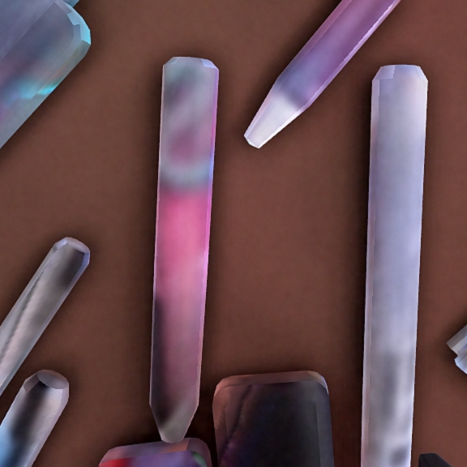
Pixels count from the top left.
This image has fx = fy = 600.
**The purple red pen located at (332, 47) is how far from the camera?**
From the viewpoint of this photo, the purple red pen located at (332, 47) is 4.6 in away.

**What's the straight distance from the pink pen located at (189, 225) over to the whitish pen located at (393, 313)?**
The straight-line distance between the pink pen located at (189, 225) and the whitish pen located at (393, 313) is 1.8 in.

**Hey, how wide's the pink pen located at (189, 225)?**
The true width of the pink pen located at (189, 225) is 0.4 in.

